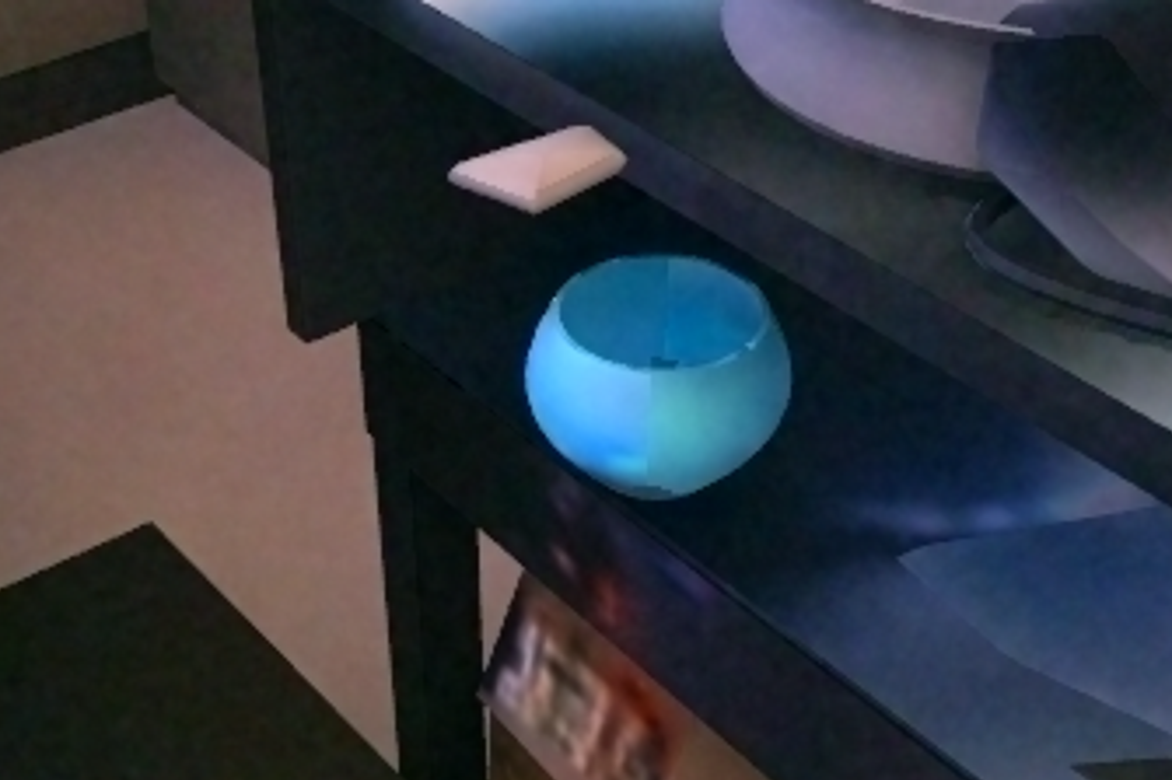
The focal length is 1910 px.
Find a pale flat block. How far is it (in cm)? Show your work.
Pixel: (526, 187)
Edge pixels: (479, 194), (618, 148)
Span in the image = √((618 - 479)² + (194 - 148)²) = 146 px
Real span ≈ 4.6 cm
Distance from the camera = focal length × real span / span in the image = 1910 × 4.6 / 146 = 60.2 cm
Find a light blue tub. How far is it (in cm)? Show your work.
Pixel: (694, 407)
Edge pixels: (542, 429), (772, 314)
Span in the image = √((772 - 542)² + (429 - 314)²) = 257 px
Real span ≈ 10.3 cm
Distance from the camera = focal length × real span / span in the image = 1910 × 10.3 / 257 = 76.5 cm
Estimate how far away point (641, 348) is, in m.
0.847
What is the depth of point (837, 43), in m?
0.569
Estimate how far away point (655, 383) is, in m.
0.748
